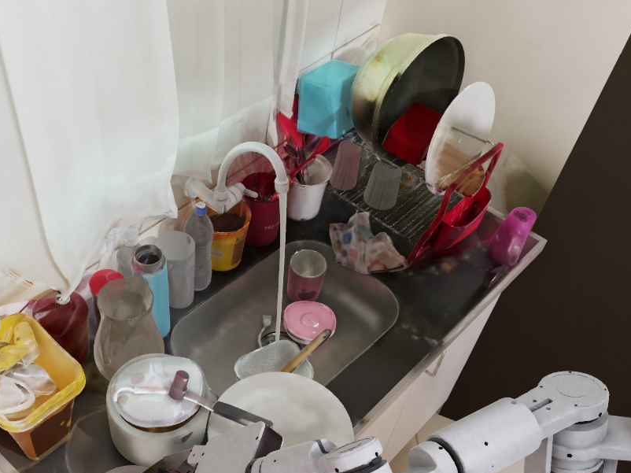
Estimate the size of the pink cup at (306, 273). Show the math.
Physical span ≈ 11.3 cm
Edge pixels: (304, 300), (309, 249)
Span in pixels = √((309 - 304)² + (300 - 249)²) = 51 px
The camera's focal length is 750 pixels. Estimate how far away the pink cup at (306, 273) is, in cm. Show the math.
Depth = focal length · physical span / span in pixels = 750 · 11.3 / 51 = 166.2 cm
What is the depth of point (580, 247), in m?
1.741
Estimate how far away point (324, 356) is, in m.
1.604
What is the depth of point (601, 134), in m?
1.531
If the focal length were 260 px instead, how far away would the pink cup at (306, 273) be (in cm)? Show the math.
Depth = focal length · physical span / span in pixels = 260 · 11.3 / 51 = 57.6 cm
